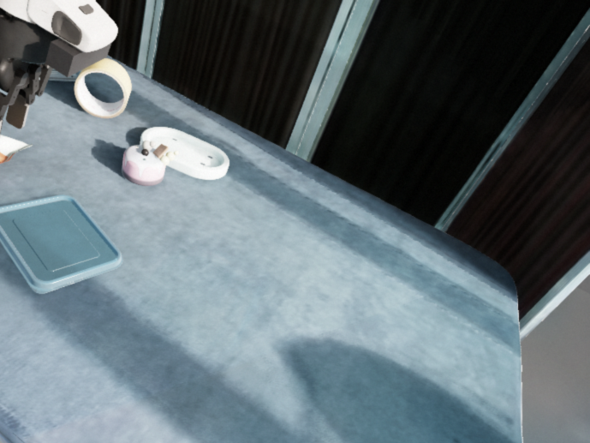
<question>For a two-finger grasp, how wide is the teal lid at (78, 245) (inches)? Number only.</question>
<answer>4.5</answer>
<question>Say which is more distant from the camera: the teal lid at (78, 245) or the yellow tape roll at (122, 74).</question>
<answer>yellow tape roll</answer>
